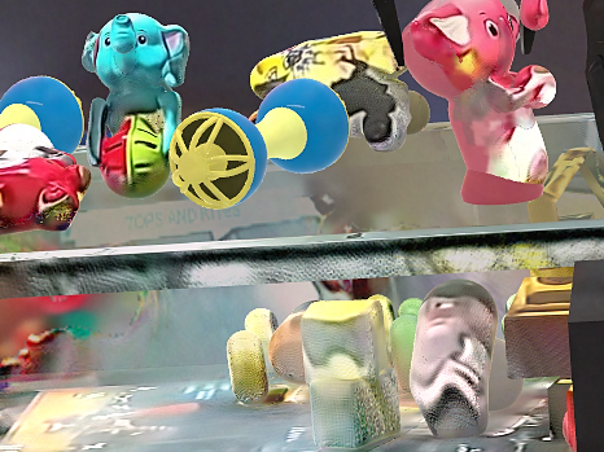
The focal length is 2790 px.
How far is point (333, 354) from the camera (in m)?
1.807
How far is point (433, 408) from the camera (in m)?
1.813
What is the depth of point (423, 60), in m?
1.695
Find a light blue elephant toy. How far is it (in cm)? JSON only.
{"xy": [132, 40], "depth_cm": 178.1}
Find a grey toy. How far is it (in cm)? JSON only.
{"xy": [468, 349], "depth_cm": 182.0}
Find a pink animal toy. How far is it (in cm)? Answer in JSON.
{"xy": [450, 61], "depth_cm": 168.5}
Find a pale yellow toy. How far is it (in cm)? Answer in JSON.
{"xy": [357, 412], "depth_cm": 179.6}
